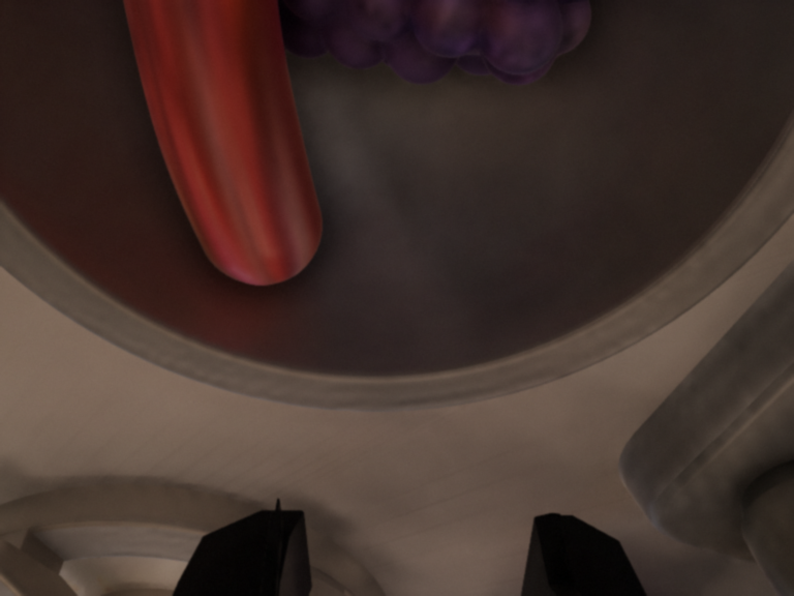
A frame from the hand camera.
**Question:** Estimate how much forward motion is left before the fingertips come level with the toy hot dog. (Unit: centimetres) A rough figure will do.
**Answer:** 5

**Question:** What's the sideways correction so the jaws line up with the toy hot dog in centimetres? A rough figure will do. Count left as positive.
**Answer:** +3

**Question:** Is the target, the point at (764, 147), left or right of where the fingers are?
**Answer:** right

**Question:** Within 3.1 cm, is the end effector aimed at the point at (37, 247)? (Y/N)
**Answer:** N

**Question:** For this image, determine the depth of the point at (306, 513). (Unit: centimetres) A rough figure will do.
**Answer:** 19

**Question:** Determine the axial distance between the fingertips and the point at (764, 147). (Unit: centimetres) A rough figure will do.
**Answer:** 5

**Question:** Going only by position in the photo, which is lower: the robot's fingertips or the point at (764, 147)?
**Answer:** the robot's fingertips

